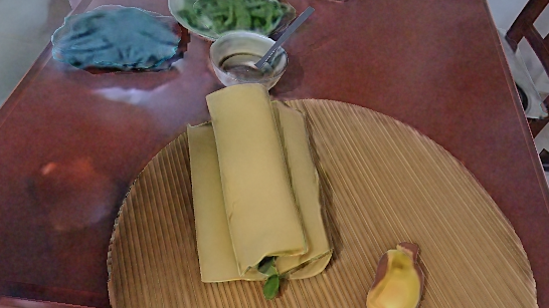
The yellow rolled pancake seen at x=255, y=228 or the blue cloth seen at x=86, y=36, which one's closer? The yellow rolled pancake.
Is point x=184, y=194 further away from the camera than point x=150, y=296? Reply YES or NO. YES.
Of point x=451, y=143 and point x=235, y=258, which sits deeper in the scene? Point x=451, y=143.
